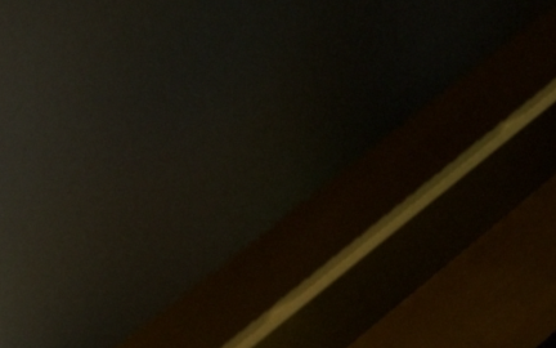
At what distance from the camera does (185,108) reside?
0.96 metres

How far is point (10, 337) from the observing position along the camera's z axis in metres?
0.94

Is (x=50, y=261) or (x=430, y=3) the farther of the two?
(x=430, y=3)

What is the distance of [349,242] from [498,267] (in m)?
0.08

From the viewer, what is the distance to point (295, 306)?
1048 millimetres

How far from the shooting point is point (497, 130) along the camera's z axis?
1.11 meters

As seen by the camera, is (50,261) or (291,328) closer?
(50,261)

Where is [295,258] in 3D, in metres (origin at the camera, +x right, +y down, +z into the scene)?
(0.008, 0.040, 1.042)

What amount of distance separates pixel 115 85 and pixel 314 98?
119mm

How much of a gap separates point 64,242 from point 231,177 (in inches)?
3.60

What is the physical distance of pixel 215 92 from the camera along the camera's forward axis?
0.97 meters

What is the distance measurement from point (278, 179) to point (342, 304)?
0.280ft

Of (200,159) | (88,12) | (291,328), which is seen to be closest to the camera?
(88,12)

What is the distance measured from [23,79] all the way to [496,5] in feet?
0.91

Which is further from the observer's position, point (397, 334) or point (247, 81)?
point (397, 334)

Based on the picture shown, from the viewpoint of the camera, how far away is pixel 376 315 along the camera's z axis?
3.559 ft

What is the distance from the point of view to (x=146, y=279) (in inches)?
38.70

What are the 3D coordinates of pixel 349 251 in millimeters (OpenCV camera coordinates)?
(35, 38, 1065)

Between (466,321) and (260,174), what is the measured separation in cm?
13.8

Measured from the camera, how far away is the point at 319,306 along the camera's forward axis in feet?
3.46

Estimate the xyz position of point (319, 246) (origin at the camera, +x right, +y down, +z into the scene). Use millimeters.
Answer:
(20, 35, 1050)

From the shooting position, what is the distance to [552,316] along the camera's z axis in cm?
105.1

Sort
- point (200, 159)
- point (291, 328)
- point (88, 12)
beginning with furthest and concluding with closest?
point (291, 328)
point (200, 159)
point (88, 12)
